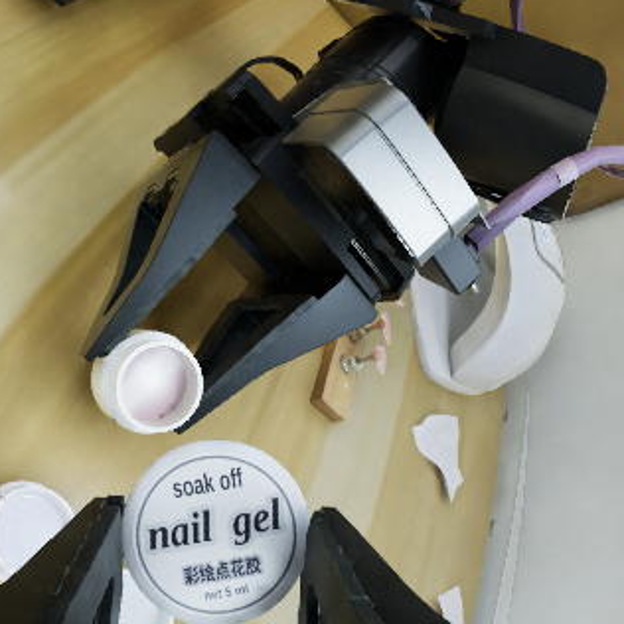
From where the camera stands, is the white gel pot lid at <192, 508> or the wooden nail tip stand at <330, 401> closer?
The white gel pot lid
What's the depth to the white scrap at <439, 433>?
0.375 meters
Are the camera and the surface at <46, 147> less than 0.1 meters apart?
No
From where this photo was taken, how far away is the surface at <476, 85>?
0.211 meters
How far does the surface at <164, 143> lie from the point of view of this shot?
0.200 meters
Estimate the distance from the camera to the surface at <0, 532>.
0.139 meters
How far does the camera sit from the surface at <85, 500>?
0.180 meters
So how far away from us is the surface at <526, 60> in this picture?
0.203 meters
